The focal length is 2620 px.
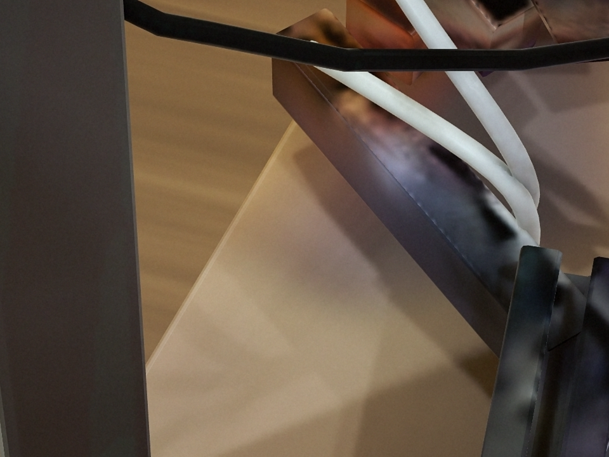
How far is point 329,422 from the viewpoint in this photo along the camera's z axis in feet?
1.915

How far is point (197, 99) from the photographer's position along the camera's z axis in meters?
1.643

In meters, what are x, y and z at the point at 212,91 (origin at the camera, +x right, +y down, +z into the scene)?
(-0.058, -0.086, 1.648)

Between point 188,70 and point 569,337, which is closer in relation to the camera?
point 569,337

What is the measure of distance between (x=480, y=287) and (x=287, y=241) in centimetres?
6.1

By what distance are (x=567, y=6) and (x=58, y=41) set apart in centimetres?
20.7

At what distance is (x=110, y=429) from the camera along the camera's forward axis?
0.494m

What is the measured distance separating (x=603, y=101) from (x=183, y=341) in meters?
0.126

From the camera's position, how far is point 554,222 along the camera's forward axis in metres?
0.621

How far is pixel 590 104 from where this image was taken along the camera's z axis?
645 millimetres

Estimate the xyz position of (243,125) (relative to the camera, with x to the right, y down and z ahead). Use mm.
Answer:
(-38, -64, 1629)

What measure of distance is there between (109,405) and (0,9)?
0.108 metres

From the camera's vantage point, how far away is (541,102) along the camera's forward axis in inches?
25.42

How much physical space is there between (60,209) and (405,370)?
6.60 inches

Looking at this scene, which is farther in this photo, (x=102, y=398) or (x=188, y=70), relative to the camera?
(x=188, y=70)

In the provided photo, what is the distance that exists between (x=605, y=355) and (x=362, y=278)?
0.256 ft

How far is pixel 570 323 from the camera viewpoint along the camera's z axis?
0.565m

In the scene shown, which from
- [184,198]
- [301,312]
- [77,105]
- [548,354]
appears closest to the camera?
[77,105]

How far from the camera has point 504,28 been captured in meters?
0.603

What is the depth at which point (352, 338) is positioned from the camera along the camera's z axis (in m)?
0.599

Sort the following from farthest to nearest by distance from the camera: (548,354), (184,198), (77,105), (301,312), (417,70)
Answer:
(184,198)
(301,312)
(548,354)
(417,70)
(77,105)

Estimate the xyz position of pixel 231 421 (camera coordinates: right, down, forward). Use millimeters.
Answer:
(-16, 43, 583)

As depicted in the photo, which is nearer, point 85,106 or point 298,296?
point 85,106
